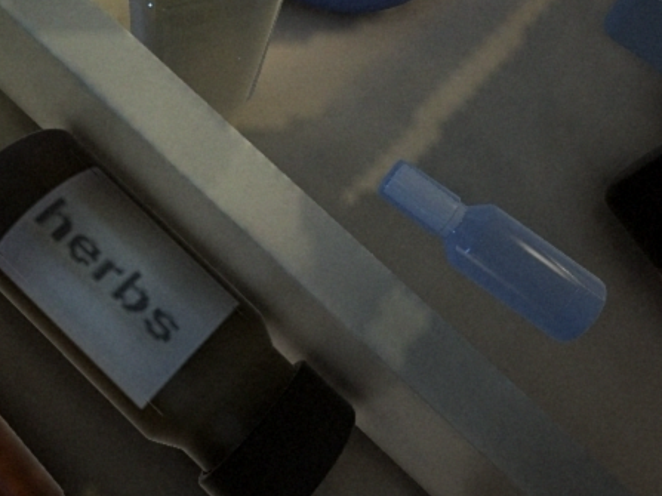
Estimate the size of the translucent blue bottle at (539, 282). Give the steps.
True size ≈ 4.9 cm
Opposite edges: (459, 225), (593, 321)
Size in pixels = √((593 - 459)² + (321 - 225)²) = 165 px
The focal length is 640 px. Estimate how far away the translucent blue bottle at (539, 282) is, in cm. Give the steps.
Distance = focal length × true size / size in pixels = 640 × 4.9 / 165 = 19.0 cm
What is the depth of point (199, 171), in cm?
13.3
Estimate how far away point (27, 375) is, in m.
0.180
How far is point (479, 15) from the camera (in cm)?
25.6
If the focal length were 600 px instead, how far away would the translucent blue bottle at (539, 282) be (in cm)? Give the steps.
Distance = focal length × true size / size in pixels = 600 × 4.9 / 165 = 17.8 cm
